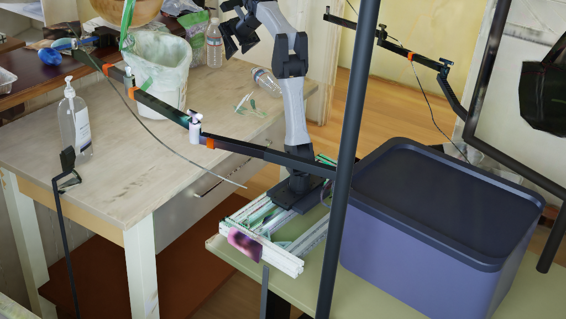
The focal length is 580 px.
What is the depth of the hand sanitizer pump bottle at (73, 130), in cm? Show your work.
Physical size ≈ 8.2 cm
Edge pixels: (60, 132), (89, 128)
Size in the image = √((89 - 60)² + (132 - 128)²) = 29 px
Depth = focal length × physical size / size in the image = 580 × 8.2 / 29 = 164.0 cm
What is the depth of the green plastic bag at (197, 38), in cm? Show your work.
Physical size ≈ 21.7 cm
Edge pixels: (191, 12), (204, 64)
Size in the image = √((204 - 191)² + (64 - 12)²) = 54 px
Depth = focal length × physical size / size in the image = 580 × 21.7 / 54 = 233.1 cm
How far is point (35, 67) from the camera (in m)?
1.846
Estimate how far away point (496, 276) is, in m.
1.280
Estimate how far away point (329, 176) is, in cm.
117.8
